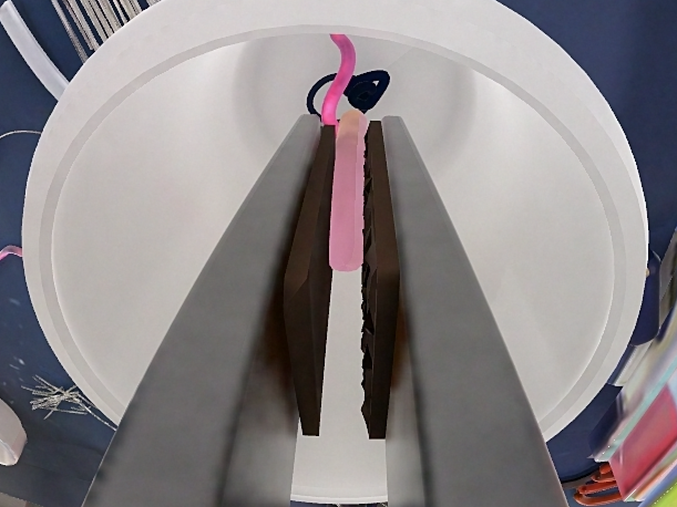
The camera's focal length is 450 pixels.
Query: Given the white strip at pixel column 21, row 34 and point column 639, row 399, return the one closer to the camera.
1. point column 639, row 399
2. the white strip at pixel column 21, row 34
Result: 2. the white strip at pixel column 21, row 34
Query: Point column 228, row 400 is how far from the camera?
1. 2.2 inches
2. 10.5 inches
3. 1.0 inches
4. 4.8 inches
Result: 3. 1.0 inches
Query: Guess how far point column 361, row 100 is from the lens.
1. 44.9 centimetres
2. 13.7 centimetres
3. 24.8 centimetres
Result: 2. 13.7 centimetres
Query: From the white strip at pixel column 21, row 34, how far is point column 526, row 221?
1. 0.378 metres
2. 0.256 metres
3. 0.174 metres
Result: 3. 0.174 metres
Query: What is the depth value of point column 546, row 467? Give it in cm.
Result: 2.1 centimetres.
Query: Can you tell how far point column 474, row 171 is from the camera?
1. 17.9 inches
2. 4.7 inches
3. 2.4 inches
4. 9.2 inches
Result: 2. 4.7 inches
